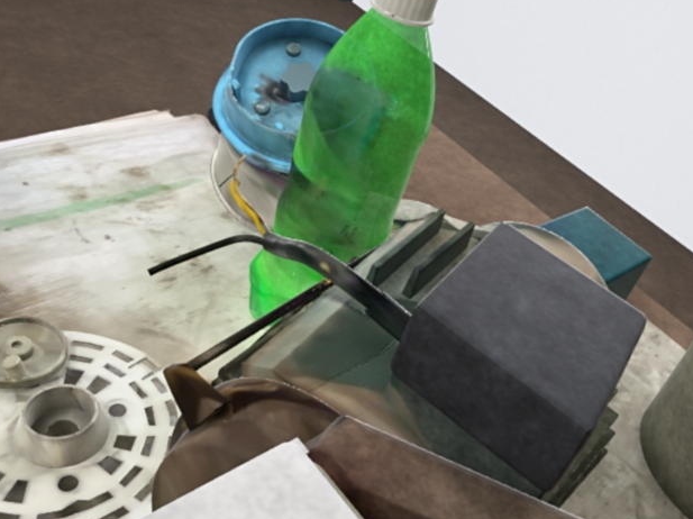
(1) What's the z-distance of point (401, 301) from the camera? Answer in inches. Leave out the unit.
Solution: 12.5
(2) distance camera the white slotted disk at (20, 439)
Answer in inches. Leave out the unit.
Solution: 13.9
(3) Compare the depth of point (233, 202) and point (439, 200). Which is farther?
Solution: point (439, 200)
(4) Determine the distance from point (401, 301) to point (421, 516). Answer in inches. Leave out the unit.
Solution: 4.2
